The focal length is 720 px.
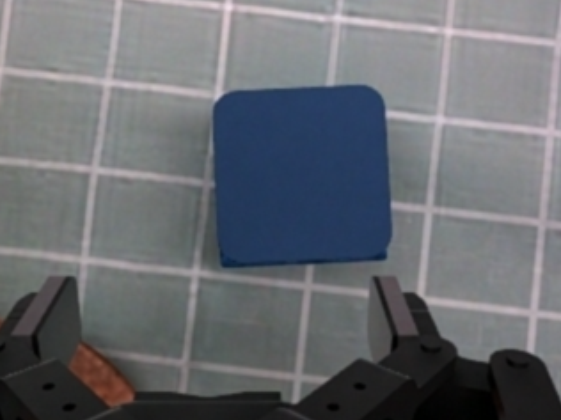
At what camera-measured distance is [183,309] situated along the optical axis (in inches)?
11.96

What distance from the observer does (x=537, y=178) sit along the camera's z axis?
310 millimetres

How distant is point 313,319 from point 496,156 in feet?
0.345

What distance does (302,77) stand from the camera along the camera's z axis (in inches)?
12.30

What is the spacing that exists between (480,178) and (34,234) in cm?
19.3

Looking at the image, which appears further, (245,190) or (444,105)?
(444,105)

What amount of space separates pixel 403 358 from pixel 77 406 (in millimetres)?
71

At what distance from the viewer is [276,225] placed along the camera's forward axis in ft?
0.825

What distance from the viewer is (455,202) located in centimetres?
30.8

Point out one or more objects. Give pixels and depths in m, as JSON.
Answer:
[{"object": "blue box", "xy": [292, 165], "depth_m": 0.253}]

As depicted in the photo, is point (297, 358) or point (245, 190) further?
point (297, 358)

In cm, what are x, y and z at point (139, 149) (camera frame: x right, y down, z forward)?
(-6.1, -2.6, 30.9)

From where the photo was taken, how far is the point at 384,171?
0.253m

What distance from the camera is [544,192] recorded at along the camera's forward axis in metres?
0.309

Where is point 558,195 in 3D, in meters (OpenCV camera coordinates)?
(0.119, -0.006, 0.309)

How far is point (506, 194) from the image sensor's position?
12.16 inches

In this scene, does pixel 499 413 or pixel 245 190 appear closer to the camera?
pixel 499 413

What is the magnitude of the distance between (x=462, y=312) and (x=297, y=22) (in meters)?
0.144
